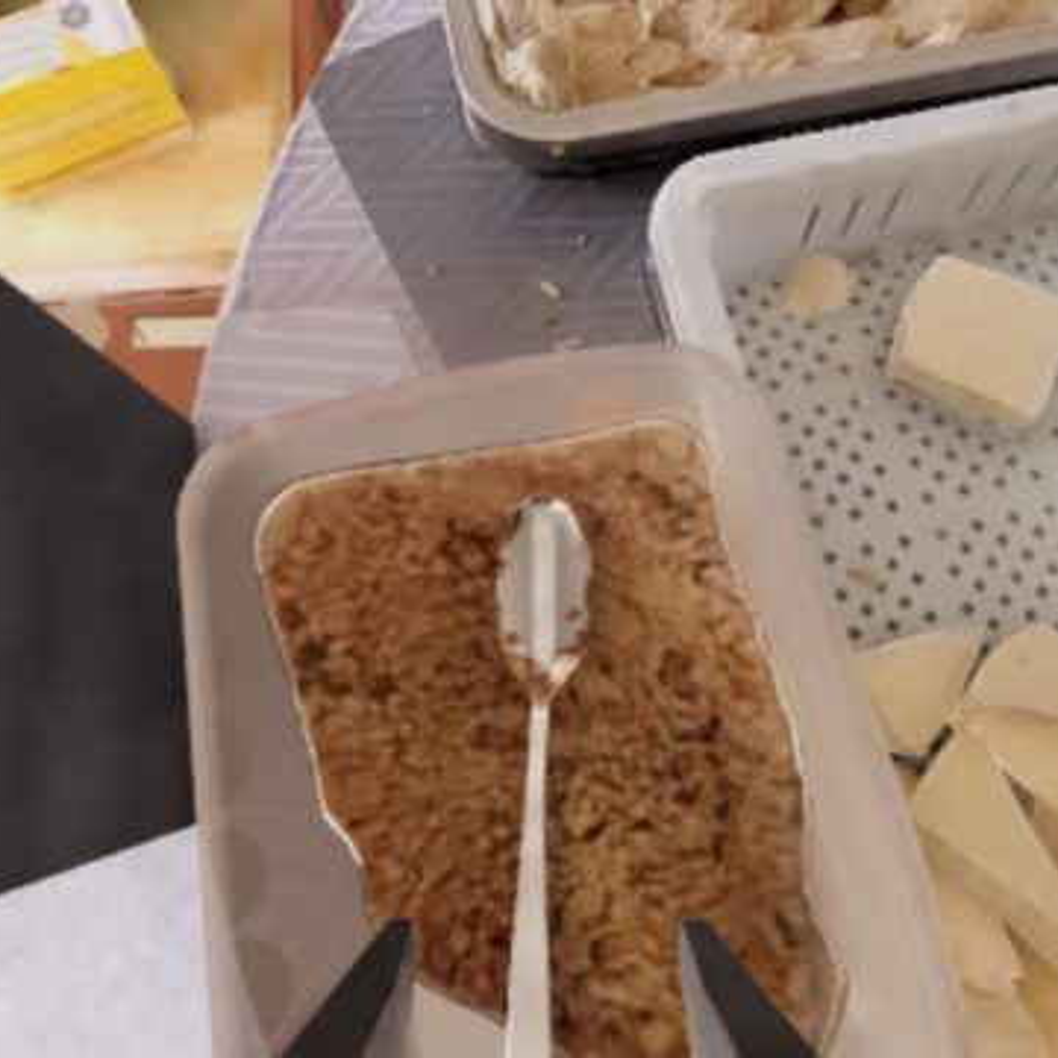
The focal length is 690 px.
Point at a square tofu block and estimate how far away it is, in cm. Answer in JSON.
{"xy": [1003, 351], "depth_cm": 24.1}
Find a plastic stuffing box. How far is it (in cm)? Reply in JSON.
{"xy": [315, 915], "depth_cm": 17.7}
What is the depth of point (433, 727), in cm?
20.9
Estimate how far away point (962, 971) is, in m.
0.173
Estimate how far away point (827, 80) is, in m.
0.238
